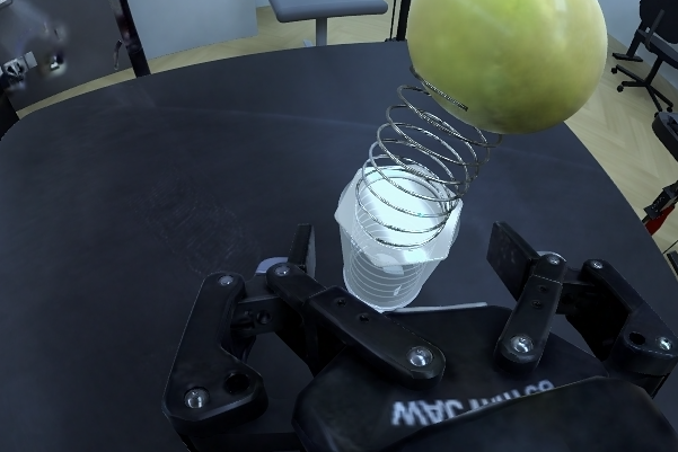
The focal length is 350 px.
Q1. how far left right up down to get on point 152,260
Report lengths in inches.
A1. 6.3 to the left / 1.4 down

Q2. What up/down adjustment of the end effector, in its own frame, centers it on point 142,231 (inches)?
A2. 0.9 down

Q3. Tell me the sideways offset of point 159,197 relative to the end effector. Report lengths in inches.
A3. 6.7 to the left

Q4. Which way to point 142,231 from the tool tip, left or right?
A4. left

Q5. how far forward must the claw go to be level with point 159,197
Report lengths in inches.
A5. 2.9

